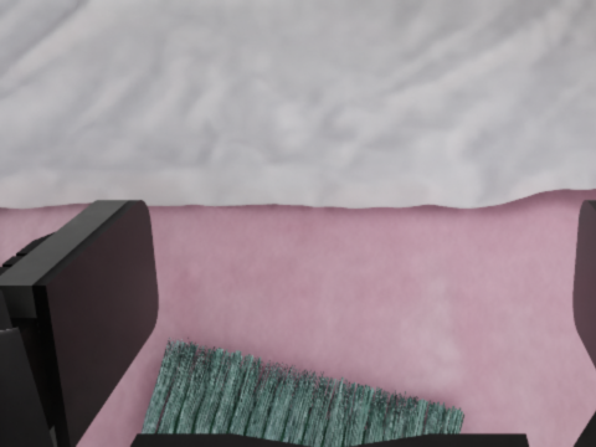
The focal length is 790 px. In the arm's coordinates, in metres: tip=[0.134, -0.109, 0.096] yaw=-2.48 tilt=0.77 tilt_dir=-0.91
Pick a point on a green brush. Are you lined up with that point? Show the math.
Green brush: pixel (205, 400)
Where the gripper would land if lowered vertically: below the picture
Error right in the picture ~ -0.067 m
Error up in the picture ~ 0.019 m
Picture right, in the arm's axes = (cos(yaw), sin(yaw)) = (cos(-2.48), sin(-2.48)) = (-0.789, -0.614)
Picture up, in the arm's axes = (-sin(yaw), cos(yaw)) = (0.614, -0.789)
Move = error right * picture right + error up * picture up = -0.067 * (-0.789, -0.614) + 0.019 * (0.614, -0.789) = (0.065, 0.026) m
Goal = tip + move = (0.134, -0.109) + (0.065, 0.026) = (0.199, -0.083) m
Length of the move = sqrt(0.065**2 + 0.026**2) = 0.070 m
Lined up (within 0.02 m)? 0.070 >= 0.02, so no
